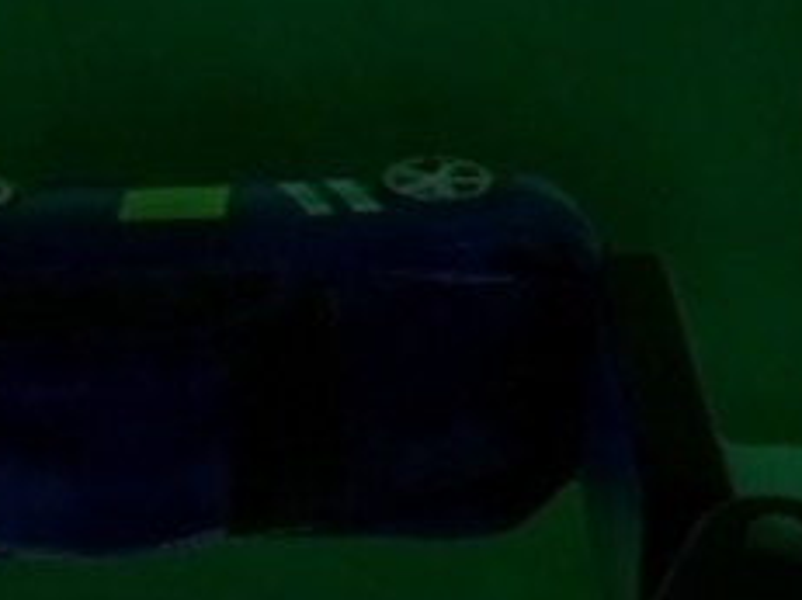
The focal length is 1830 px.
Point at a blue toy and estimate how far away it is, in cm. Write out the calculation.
Position in the image: (50, 424)
Edges: (205, 176), (221, 540)
Apparent span = √((221 − 205)² + (540 − 176)²) = 364 px
Real span ≈ 3.1 cm
Distance = focal length × real span ÷ apparent span = 1830 × 3.1 ÷ 364 = 15.6 cm
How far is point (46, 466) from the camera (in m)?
0.146
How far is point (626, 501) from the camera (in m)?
0.139
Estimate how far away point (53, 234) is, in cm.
15.0
